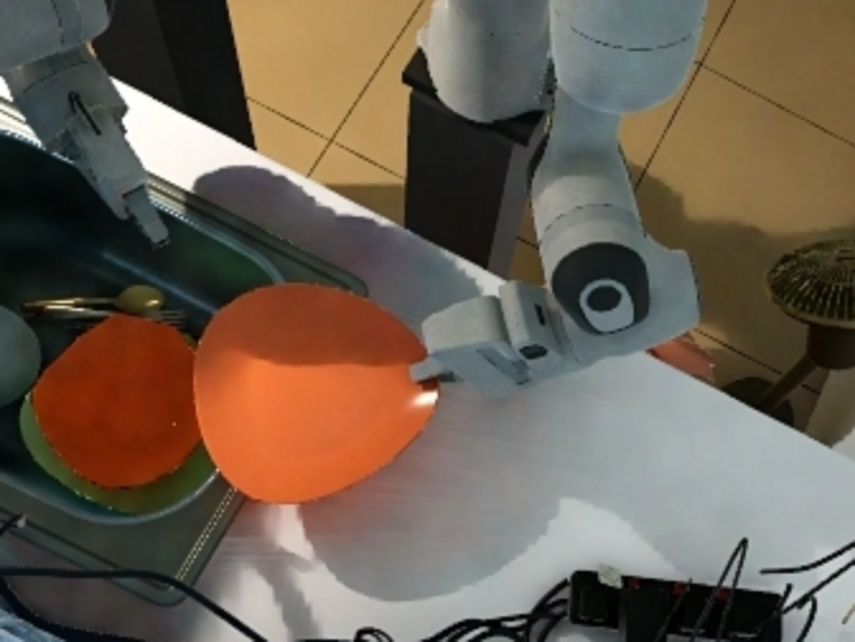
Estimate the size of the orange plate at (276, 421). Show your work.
Real span ≈ 22.9 cm
Edge pixels: (203, 437), (412, 333)
Apparent span = sqrt((412 - 203)^2 + (437 - 333)^2) = 233 px
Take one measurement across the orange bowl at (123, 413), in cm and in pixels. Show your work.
Real span ≈ 19.5 cm
Edge pixels: (76, 341), (177, 467)
Apparent span = sqrt((177 - 76)^2 + (467 - 341)^2) = 161 px
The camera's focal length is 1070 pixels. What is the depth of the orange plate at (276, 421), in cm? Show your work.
Distance = focal length * real span / apparent span = 1070 * 22.9 / 233 = 105.2 cm
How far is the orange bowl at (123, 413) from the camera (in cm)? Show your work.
Distance = focal length * real span / apparent span = 1070 * 19.5 / 161 = 129.6 cm
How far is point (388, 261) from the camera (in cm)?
123.1
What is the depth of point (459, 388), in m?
1.205
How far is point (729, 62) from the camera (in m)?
2.446
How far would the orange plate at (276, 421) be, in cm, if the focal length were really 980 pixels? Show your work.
Distance = focal length * real span / apparent span = 980 * 22.9 / 233 = 96.3 cm
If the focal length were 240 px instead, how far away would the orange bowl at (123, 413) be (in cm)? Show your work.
Distance = focal length * real span / apparent span = 240 * 19.5 / 161 = 29.1 cm
